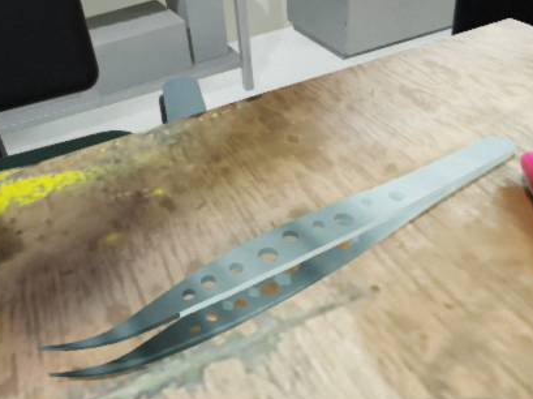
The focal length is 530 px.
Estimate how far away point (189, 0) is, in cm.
165.4
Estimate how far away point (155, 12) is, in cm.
176.5
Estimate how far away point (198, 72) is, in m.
1.71
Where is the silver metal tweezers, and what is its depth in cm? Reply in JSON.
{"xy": [455, 168], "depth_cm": 12.9}
